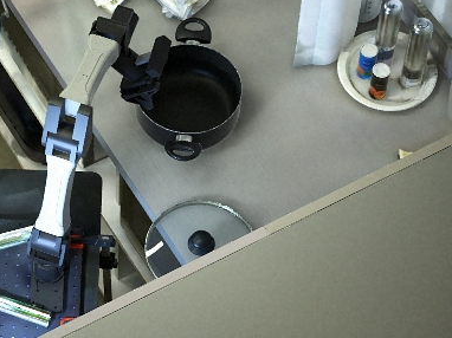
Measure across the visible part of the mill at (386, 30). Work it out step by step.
True span ≈ 5.2 cm
Edge pixels: (376, 28), (398, 33)
Span in the image = √((398 - 376)² + (33 - 28)²) = 23 px
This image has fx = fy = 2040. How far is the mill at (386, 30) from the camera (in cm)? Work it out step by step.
Distance from the camera = focal length × true span / span in the image = 2040 × 5.2 / 23 = 461.2 cm
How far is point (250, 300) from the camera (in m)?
2.96
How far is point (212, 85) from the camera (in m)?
4.71
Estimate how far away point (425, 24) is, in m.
4.56
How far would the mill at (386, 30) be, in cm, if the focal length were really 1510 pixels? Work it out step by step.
Distance from the camera = focal length × true span / span in the image = 1510 × 5.2 / 23 = 341.4 cm
